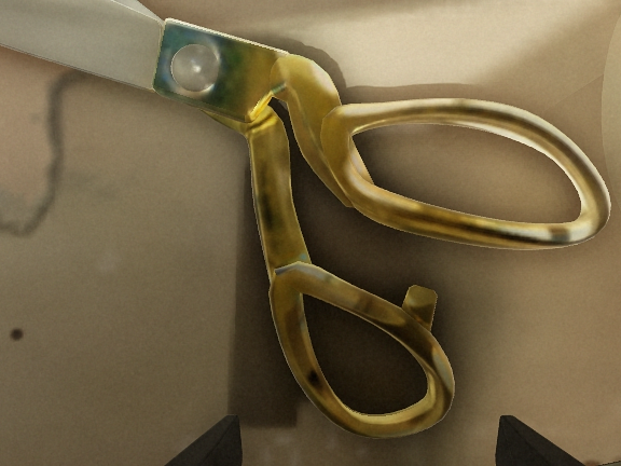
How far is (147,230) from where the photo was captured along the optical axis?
15.1 cm

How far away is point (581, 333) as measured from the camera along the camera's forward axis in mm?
137

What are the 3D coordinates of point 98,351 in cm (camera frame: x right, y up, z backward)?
(-6.4, -3.6, -15.1)

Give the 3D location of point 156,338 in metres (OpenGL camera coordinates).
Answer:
(-0.046, -0.032, -0.149)

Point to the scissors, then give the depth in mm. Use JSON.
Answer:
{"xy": [164, 56], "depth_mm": 139}

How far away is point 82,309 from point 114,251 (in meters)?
0.020

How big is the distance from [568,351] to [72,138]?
0.546 ft

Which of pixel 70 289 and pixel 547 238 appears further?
pixel 70 289

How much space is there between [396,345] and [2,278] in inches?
4.83

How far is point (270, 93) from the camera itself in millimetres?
138

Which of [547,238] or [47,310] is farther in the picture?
[47,310]

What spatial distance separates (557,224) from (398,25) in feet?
0.257

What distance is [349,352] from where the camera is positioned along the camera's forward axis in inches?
5.66

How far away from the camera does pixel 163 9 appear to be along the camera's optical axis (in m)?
0.155

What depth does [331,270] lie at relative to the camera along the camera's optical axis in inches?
5.73

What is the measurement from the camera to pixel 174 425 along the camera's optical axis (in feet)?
0.484

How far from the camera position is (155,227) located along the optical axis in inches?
5.95
